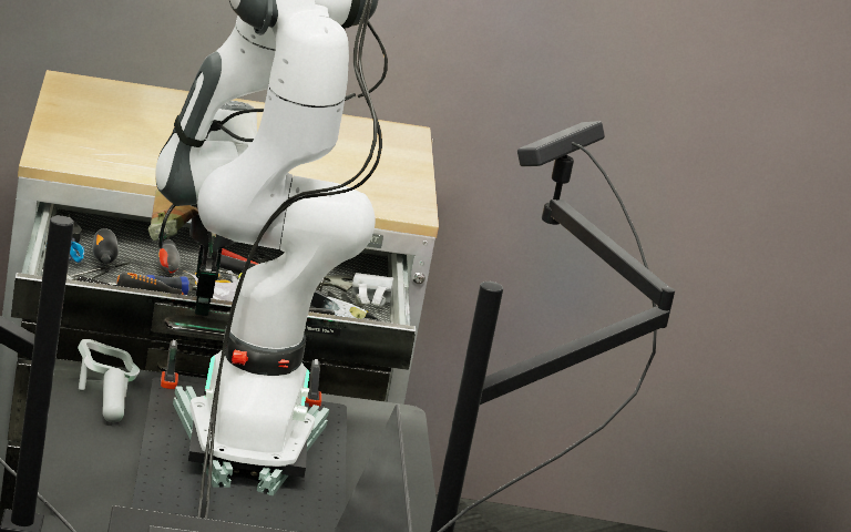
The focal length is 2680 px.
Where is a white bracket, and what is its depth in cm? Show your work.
Pixel: (377, 284)
Edge pixels: (352, 288), (392, 293)
Size in the image = √((392 − 352)² + (293 − 288)²) = 40 px
Physical size ≈ 6.7 cm
Depth = focal length × physical size ÷ size in the image = 2680 × 6.7 ÷ 40 = 448.9 cm
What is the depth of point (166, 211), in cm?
417.5
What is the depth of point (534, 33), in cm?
509.1
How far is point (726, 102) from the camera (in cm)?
515.2
